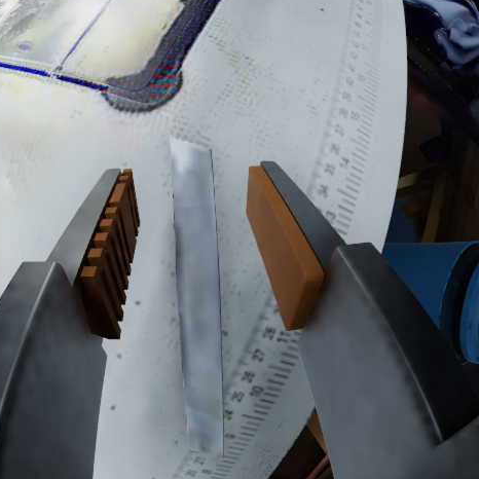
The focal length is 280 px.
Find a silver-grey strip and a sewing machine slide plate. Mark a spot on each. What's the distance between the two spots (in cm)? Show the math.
Silver-grey strip: at (199, 312), depth: about 9.5 cm
Sewing machine slide plate: at (54, 30), depth: about 10.8 cm
Offset in the image plane: about 15.2 cm
Depth offset = 10.8 - 9.5 = 1.3 cm
Straight-line distance = sqrt(offset in the image plane^2 + depth offset^2) = sqrt(15.2^2 + 1.3^2) = 15.3 cm
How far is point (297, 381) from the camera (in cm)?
9.6
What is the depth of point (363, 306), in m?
0.026
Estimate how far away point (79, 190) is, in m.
0.101
